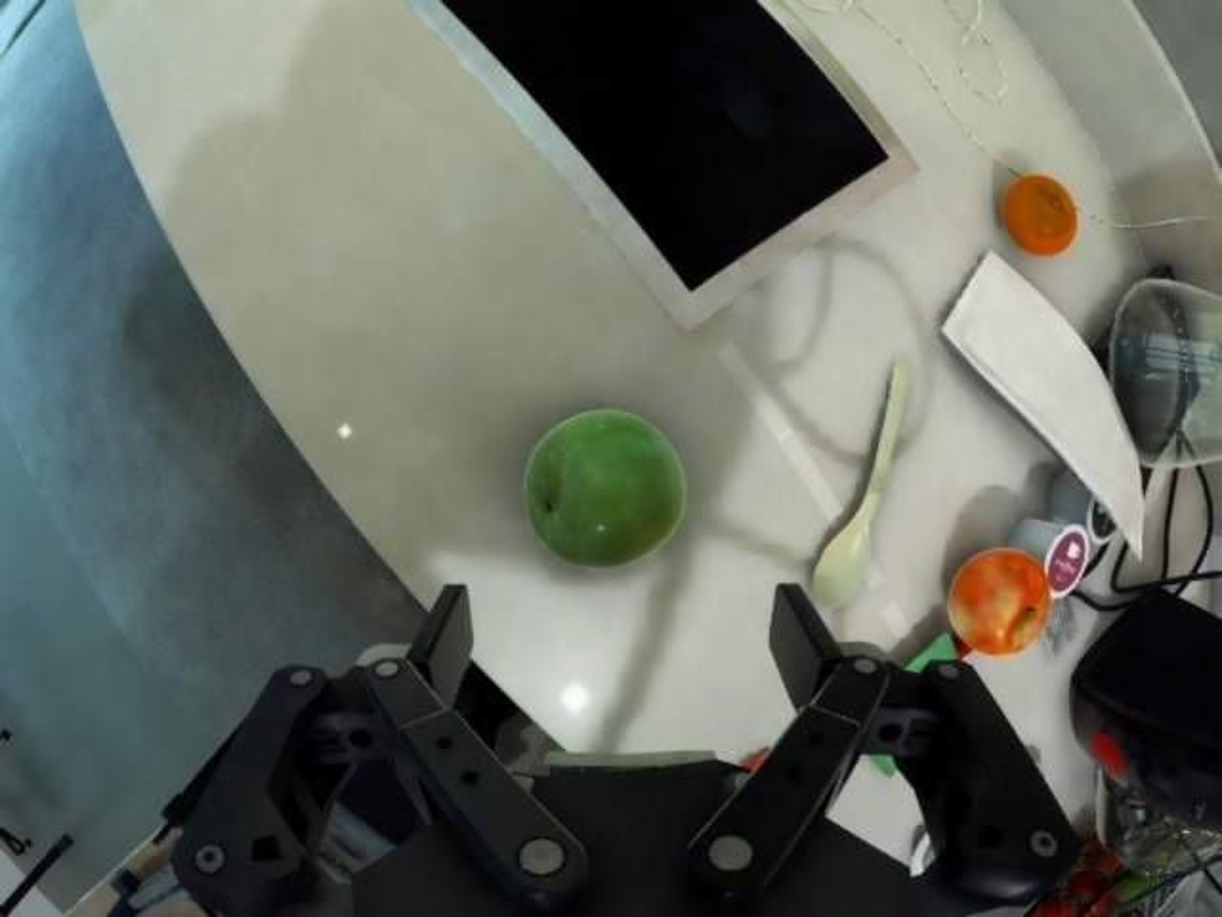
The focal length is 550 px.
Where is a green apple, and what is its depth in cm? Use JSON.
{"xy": [592, 505], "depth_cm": 21.2}
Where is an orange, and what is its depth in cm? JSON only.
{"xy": [1047, 228], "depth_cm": 23.1}
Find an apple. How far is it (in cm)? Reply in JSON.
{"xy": [1001, 614], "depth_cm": 24.6}
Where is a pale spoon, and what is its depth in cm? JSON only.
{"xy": [850, 543], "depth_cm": 29.0}
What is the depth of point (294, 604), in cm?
116.5
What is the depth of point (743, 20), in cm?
26.2
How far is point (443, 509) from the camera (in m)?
0.278
